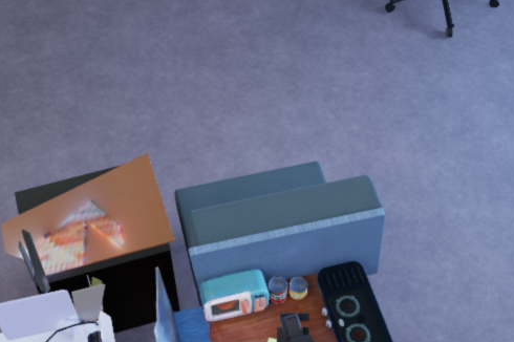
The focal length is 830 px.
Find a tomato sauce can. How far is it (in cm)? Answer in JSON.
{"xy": [274, 294], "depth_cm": 290.9}
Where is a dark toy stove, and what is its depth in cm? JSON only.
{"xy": [334, 281], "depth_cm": 295.7}
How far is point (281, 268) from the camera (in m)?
2.942
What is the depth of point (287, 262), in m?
2.920
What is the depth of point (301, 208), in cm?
282.9
